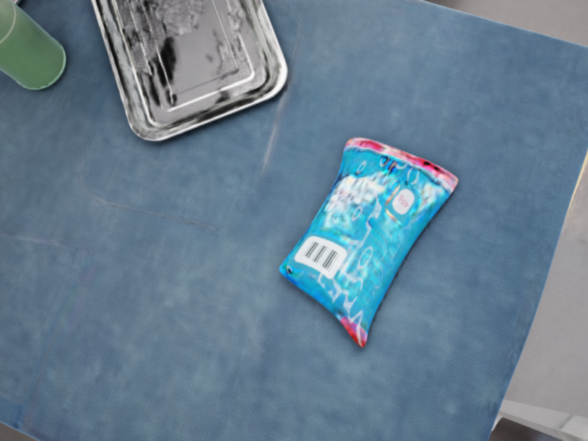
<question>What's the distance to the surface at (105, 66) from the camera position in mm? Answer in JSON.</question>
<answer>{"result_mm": 773}</answer>
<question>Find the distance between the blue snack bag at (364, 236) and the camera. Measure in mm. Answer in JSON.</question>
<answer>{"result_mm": 646}</answer>
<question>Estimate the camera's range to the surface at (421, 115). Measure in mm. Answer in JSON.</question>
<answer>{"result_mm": 702}</answer>
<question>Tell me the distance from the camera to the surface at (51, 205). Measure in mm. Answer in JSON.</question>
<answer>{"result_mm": 741}</answer>
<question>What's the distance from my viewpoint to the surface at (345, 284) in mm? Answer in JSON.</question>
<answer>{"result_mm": 645}</answer>
